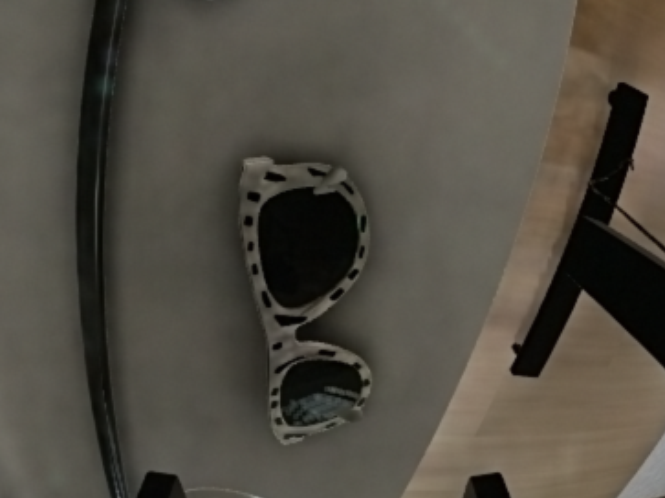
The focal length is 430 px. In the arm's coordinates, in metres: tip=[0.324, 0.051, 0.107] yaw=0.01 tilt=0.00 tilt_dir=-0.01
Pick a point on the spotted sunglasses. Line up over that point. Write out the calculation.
Spotted sunglasses: at (325, 240)
Where the gripper would land: (326, 318)
Error right in the picture ≈ 0.000 m
Error up in the picture ≈ 0.037 m
Picture right, in the arm's axes = (cos(yaw), sin(yaw)) = (cos(0.01), sin(0.01)) = (1.000, 0.010)
Picture up, in the arm's axes = (-sin(yaw), cos(yaw)) = (-0.010, 1.000)
Move = error right * picture right + error up * picture up = 0.000 * (1.000, 0.010) + 0.037 * (-0.010, 1.000) = (0.000, 0.037) m
New position = tip + move = (0.324, 0.051) + (0.000, 0.037) = (0.324, 0.088) m
Distance to move = sqrt(0.000^2 + 0.037^2) = 0.037 m
Lined up already (within 0.02 m)? 0.037 >= 0.02, so no
